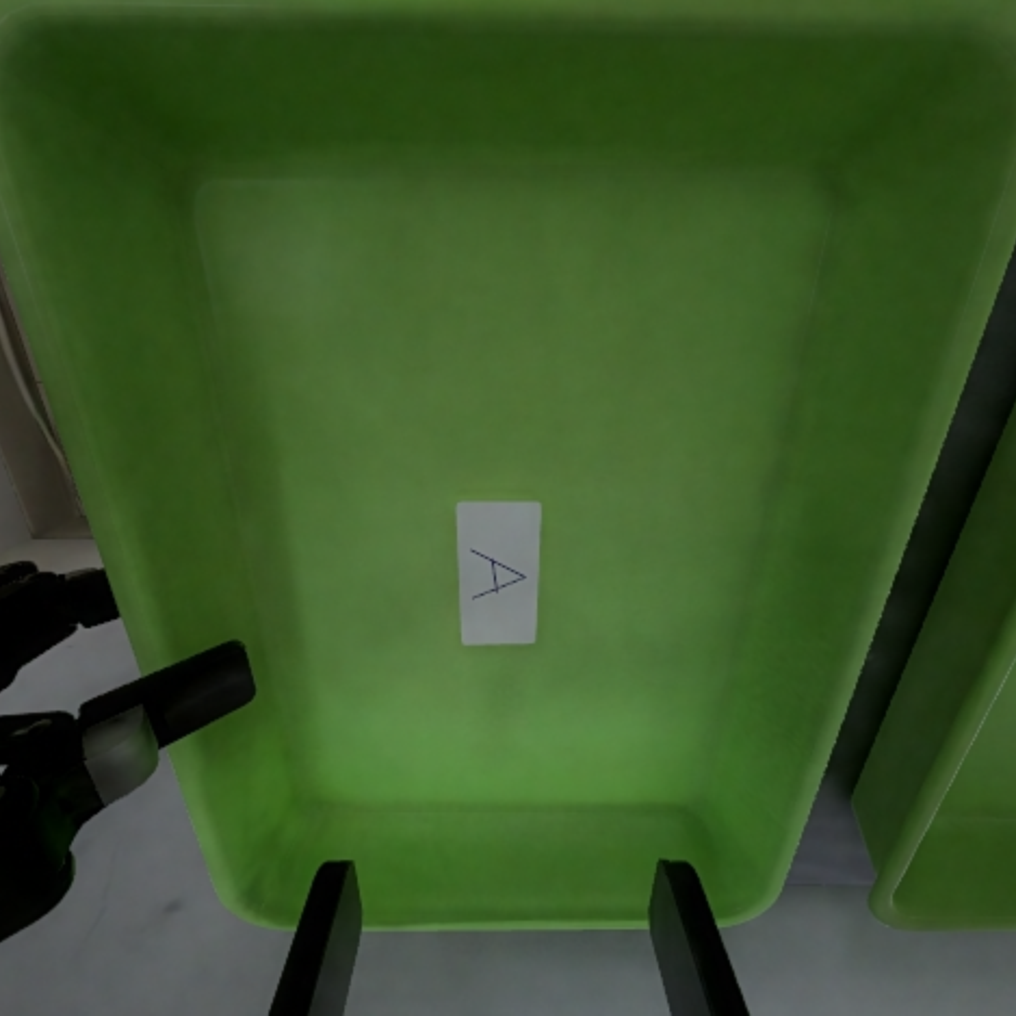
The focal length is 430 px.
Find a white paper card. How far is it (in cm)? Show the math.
Position in the image: (497, 581)
Edges: (459, 574), (539, 574)
Apparent size = 539 - 459 = 80 px
Real size ~ 3.7 cm
Depth = focal length * real size / apparent size = 430 * 3.7 / 80 = 19.9 cm
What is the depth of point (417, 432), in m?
0.178
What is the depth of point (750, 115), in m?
0.126
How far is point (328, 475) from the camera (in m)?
0.184
